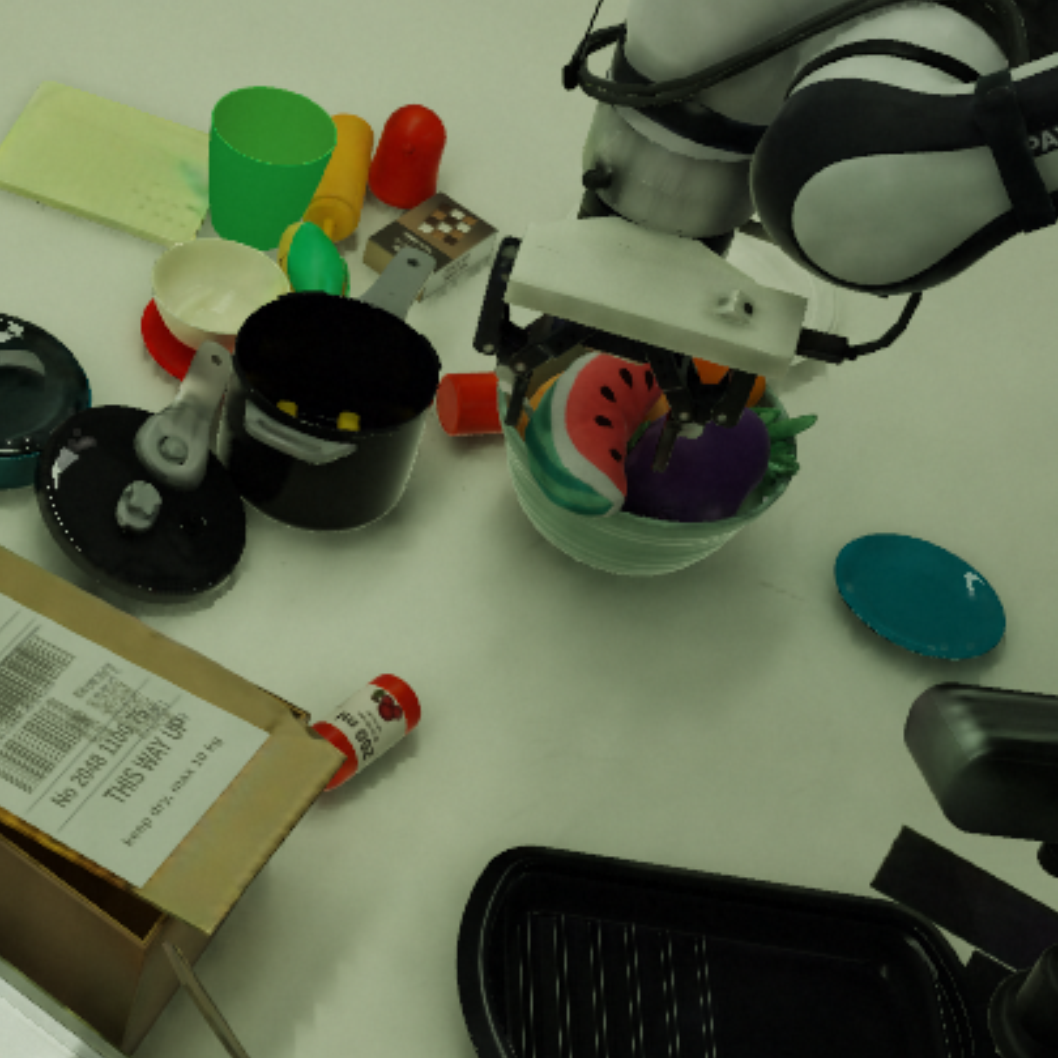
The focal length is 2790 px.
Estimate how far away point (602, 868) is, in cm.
134.7
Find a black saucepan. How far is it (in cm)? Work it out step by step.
Position in the image: (346, 338)
Edges: (308, 530), (347, 295)
Span in the image = sqrt((347 - 308)^2 + (530 - 295)^2) = 238 px
True span: about 13.6 cm
Depth = focal length * true span / span in the image = 2790 * 13.6 / 238 = 159.4 cm
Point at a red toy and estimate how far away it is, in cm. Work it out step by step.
Position in the image: (408, 160)
Edges: (397, 206), (418, 105)
Span in the image = sqrt((418 - 397)^2 + (206 - 105)^2) = 103 px
True span: about 6.5 cm
Depth = focal length * true span / span in the image = 2790 * 6.5 / 103 = 176.1 cm
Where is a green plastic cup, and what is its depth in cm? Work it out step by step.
Position in the image: (267, 176)
Edges: (272, 86), (272, 248)
Span in the image = 248 - 86 = 162 px
True span: about 9.9 cm
Depth = focal length * true span / span in the image = 2790 * 9.9 / 162 = 170.5 cm
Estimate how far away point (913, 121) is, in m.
1.14
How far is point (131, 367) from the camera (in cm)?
160.8
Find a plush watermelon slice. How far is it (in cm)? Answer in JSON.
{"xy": [589, 419], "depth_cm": 144.6}
